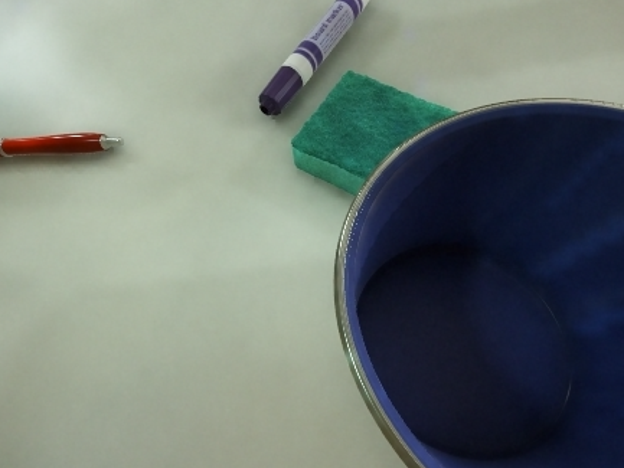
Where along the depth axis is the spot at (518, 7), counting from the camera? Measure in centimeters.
22.9 cm.

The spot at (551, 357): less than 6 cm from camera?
No.

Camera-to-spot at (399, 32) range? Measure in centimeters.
23.0 cm.

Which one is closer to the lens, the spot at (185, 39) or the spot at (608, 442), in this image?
The spot at (608, 442).

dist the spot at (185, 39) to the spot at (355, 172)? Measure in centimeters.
18.8 cm.

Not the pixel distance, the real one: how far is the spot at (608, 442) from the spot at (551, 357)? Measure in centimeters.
3.8 cm.

